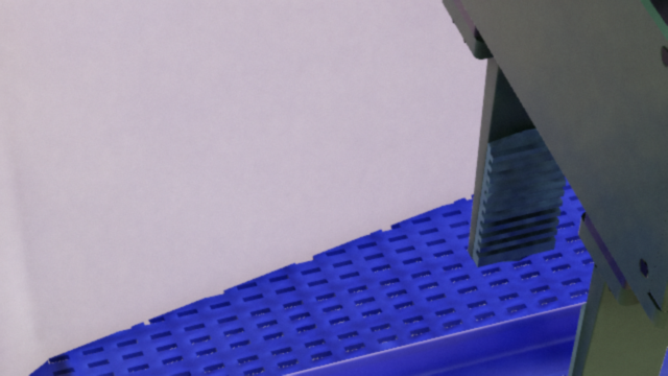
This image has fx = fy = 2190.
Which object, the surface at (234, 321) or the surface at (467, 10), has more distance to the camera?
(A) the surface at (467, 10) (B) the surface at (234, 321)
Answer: B
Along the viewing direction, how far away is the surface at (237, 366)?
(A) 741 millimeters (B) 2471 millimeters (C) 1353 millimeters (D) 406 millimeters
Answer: A
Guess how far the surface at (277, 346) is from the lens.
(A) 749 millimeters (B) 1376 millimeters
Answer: A
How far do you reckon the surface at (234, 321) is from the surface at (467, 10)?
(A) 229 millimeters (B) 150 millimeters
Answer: A
